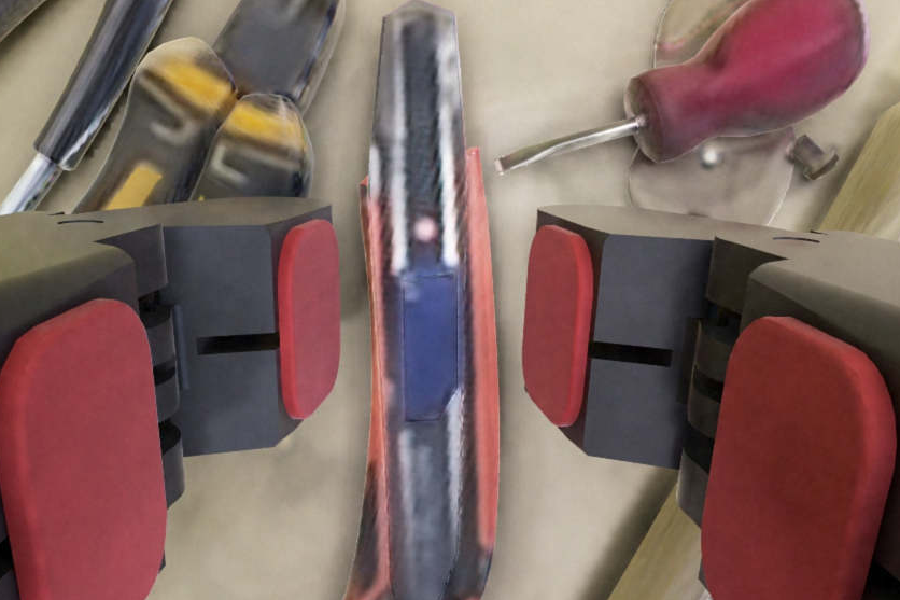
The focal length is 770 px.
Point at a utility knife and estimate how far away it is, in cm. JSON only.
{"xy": [424, 298], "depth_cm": 17.8}
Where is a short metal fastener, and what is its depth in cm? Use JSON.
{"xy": [807, 156], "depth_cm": 19.2}
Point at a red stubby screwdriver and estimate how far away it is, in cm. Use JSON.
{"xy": [744, 95], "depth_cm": 17.7}
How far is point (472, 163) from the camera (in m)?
0.181
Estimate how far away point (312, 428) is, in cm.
19.4
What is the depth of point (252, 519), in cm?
19.2
